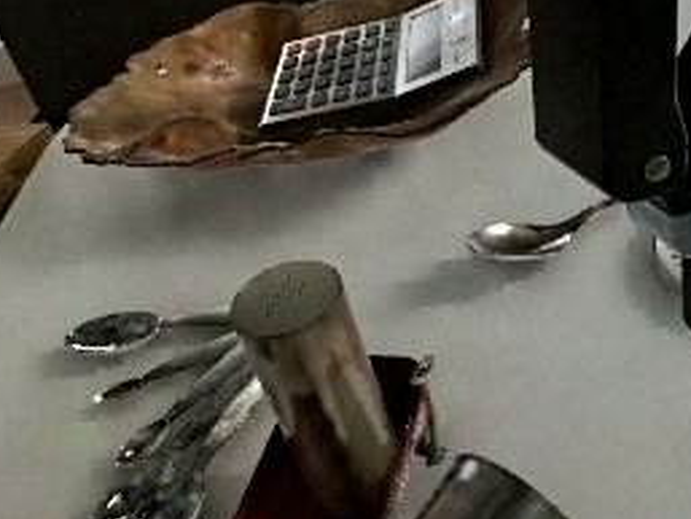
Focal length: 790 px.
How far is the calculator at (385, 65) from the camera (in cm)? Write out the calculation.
Physical size ≈ 13.7 cm
Opposite edges: (266, 104), (481, 35)
Size in the image = √((481 - 266)² + (104 - 35)²) = 226 px
Depth = focal length × physical size / size in the image = 790 × 13.7 / 226 = 47.9 cm
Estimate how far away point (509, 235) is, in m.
0.373
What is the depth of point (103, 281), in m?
0.464
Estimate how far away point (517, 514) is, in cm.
20.9
